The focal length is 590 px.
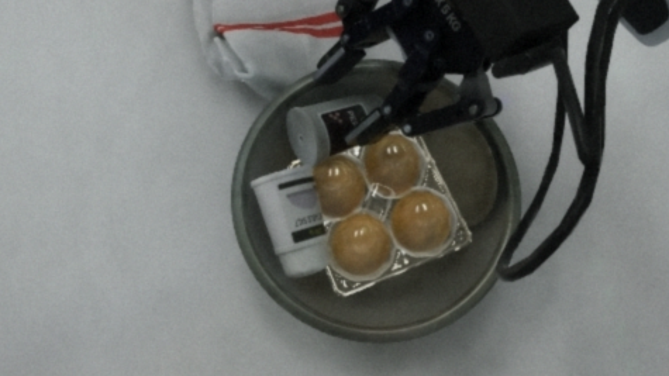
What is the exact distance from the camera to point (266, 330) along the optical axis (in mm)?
458

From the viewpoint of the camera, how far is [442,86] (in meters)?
0.424

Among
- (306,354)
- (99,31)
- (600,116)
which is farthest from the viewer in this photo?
(99,31)

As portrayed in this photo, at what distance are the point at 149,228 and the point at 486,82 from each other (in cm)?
28.9

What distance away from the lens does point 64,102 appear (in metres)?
0.504

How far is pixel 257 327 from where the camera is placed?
0.459 m

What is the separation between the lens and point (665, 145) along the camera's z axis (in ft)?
1.626

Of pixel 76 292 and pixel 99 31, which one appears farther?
pixel 99 31

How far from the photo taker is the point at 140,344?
1.496 feet

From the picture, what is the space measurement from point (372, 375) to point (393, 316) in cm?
6.6

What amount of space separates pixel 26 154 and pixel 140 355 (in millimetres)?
187

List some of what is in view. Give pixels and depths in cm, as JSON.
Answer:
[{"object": "white container", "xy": [293, 213], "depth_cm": 39.0}]

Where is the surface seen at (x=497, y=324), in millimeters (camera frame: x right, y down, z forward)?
(129, 107, 458)

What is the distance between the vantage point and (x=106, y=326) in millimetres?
459

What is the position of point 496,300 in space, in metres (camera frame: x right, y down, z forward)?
(0.129, 0.089, 0.463)

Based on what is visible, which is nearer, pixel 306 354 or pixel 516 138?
pixel 306 354

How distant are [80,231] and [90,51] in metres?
0.156

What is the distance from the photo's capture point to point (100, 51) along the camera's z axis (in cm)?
51.6
